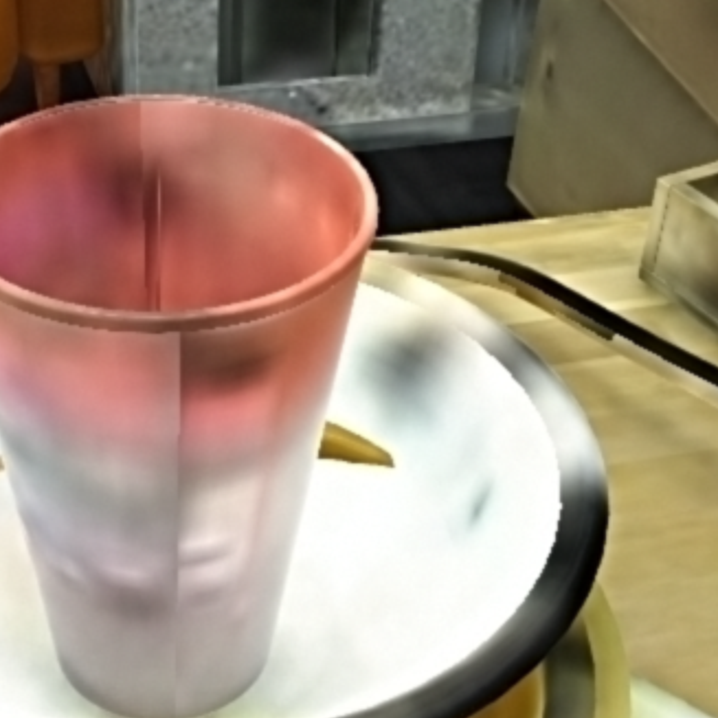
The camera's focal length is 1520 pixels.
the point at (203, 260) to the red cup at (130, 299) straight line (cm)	1.9
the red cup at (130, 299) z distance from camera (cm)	33.8
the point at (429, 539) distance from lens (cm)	36.4
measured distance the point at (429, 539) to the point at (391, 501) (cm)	1.7
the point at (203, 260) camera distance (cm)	33.4
